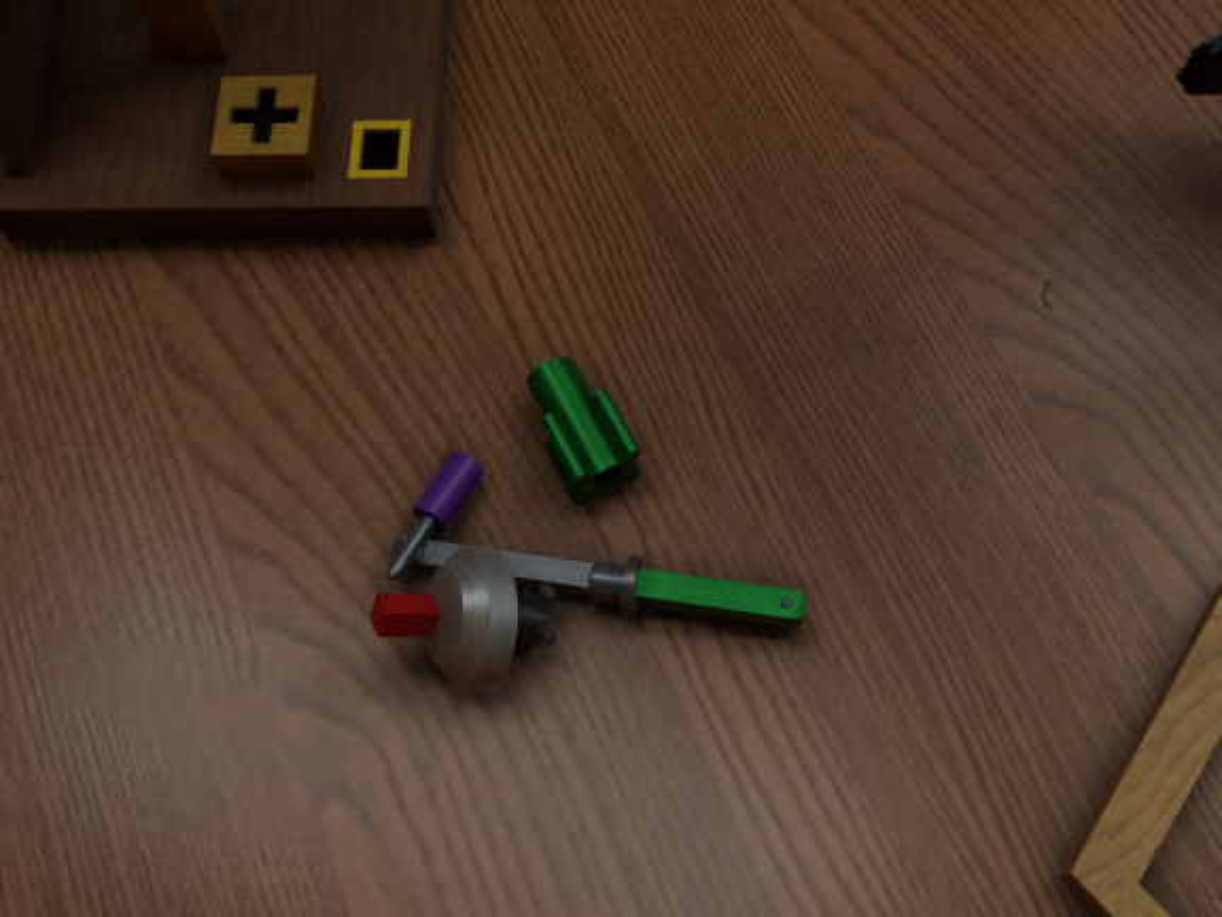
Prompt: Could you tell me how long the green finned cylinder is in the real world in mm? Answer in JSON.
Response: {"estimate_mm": 48}

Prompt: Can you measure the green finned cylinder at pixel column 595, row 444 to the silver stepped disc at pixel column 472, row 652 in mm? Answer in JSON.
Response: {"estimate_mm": 86}

